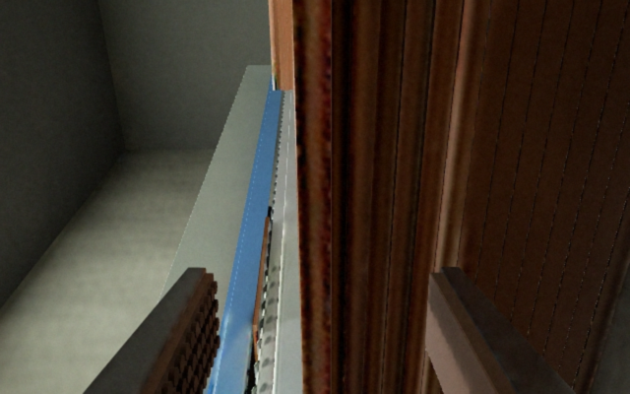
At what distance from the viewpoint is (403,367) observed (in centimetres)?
23.6

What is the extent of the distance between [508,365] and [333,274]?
0.436 feet

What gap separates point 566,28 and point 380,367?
16.1cm

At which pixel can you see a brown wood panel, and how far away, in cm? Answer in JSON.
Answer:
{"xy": [307, 117], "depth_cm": 12.3}

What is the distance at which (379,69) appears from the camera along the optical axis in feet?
0.580

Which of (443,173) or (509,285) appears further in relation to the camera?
(509,285)

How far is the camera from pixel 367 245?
20.3cm

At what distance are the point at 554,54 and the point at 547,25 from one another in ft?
0.035

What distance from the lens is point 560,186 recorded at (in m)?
0.196

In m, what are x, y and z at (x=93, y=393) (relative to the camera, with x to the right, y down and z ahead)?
(-0.033, 0.029, 0.076)

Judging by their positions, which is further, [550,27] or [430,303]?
[550,27]

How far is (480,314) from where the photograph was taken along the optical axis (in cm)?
10.0

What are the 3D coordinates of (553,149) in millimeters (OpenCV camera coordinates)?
(88, -18, 189)

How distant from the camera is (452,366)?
0.337 feet

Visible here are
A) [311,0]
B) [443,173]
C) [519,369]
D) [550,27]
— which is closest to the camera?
[519,369]

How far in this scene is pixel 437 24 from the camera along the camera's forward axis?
16.8cm

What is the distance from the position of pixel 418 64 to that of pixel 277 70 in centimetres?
94.2

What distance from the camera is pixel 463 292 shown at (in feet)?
0.361
